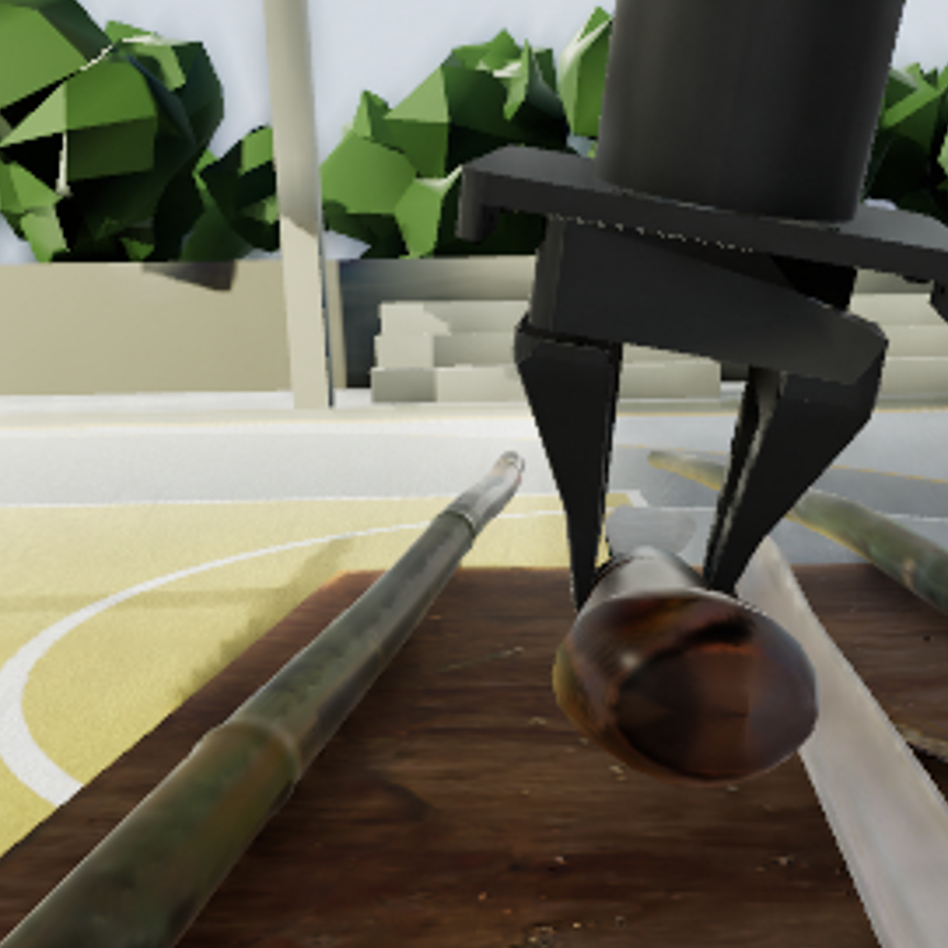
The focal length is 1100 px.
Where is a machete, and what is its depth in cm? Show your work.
Position in the image: (631, 641)
Edge pixels: (582, 734), (741, 600)
Span in the image = sqrt((741 - 582)^2 + (734 - 600)^2) = 208 px
Actual span: about 3.4 cm
Depth = focal length * actual span / span in the image = 1100 * 3.4 / 208 = 18.0 cm
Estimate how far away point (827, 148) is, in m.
0.209
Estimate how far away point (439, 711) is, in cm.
39.2
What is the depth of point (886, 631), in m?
0.484
